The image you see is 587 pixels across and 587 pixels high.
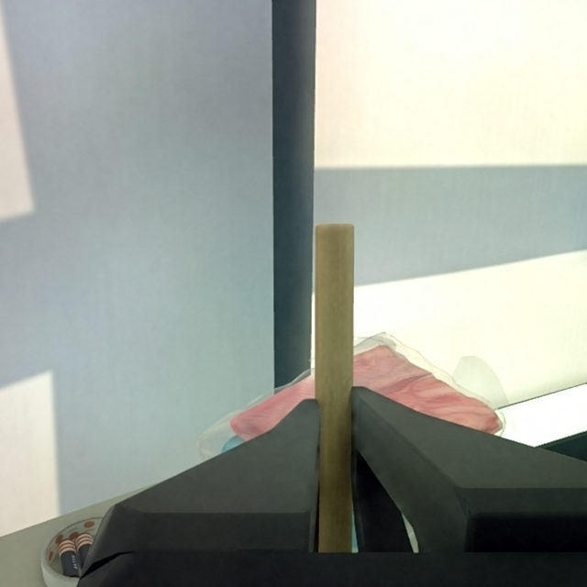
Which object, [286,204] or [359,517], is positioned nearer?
[359,517]

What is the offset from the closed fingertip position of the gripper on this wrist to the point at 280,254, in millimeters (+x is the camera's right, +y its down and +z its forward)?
(-27, -82, 845)

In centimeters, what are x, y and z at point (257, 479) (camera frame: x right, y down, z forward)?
(-0.4, 2.0, 7.3)

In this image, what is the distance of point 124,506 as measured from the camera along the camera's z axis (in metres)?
0.063

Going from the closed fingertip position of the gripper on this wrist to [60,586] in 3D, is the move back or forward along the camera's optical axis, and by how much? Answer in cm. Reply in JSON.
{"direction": "forward", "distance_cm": 42.5}

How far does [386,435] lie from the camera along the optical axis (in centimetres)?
9.2

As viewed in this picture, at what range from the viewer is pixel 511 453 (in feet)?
0.242

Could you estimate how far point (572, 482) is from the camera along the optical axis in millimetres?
62

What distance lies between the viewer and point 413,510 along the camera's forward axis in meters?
0.077

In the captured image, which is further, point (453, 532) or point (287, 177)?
point (287, 177)

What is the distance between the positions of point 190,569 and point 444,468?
2.6 cm

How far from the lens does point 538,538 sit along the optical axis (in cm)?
5.8

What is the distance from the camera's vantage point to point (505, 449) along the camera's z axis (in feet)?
0.248

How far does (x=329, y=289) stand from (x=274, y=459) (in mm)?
53

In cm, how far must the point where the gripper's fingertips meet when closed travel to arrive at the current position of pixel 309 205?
85.9

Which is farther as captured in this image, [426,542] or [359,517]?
[359,517]

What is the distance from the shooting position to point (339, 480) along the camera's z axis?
133 millimetres

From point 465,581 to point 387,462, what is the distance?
0.123 ft

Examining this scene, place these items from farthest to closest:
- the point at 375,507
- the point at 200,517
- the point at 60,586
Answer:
the point at 60,586 → the point at 375,507 → the point at 200,517

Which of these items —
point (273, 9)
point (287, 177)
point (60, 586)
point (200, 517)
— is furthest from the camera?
point (287, 177)

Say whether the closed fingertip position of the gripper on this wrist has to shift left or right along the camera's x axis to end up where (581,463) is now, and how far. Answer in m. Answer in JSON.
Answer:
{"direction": "right", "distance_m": 0.021}

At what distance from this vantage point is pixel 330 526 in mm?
134

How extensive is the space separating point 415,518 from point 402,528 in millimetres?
41

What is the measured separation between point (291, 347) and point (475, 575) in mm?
990

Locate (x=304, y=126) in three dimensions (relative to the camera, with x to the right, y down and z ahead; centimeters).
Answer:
(1.6, -22.9, 94.0)

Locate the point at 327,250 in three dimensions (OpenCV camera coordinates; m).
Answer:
(0.006, -0.008, 0.130)
